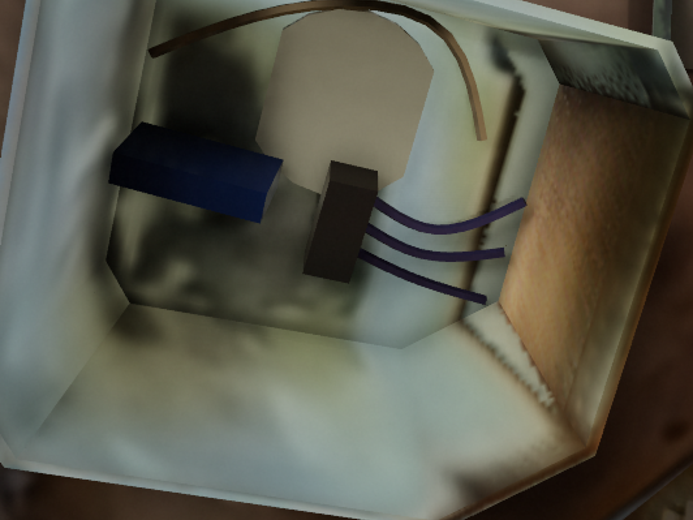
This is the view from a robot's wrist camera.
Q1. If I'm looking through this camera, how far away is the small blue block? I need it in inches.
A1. about 4.4 in

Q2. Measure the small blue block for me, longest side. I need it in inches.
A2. about 0.7 in

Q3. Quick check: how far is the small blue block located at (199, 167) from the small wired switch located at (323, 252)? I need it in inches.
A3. about 0.7 in

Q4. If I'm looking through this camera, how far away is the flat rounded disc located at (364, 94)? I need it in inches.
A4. about 4.7 in

